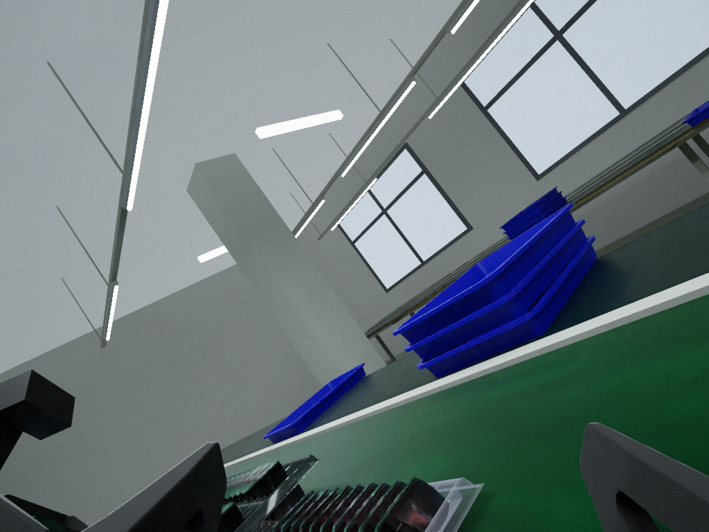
Prompt: Using depth, how far is the spot at (400,377) from the spot at (178,528) in cm? Leave out the unit.
Response: 125.0

Prompt: need distance the spot at (498,476) to the spot at (647,394)
(in cm) Leave out the unit.
Response: 16.9

Prompt: How much extra distance from the camera does the spot at (136,77) have compared with the spot at (400,377) in cm? Leave out the unit.
Response: 40.8

Prompt: How far from the camera would you say the spot at (653,369) is in cm? Leave out the unit.
Response: 44.3

Prompt: What is the distance between the camera and the spot at (498,476) in cm? Leave out the unit.
Response: 45.3

Prompt: Give me the depth of the spot at (581,494). (in cm) Leave out the unit.
Response: 34.9

Prompt: Please determine how far apart the spot at (653,369) and the spot at (136,77) are. (in cm) Leave out the unit.
Response: 192.2

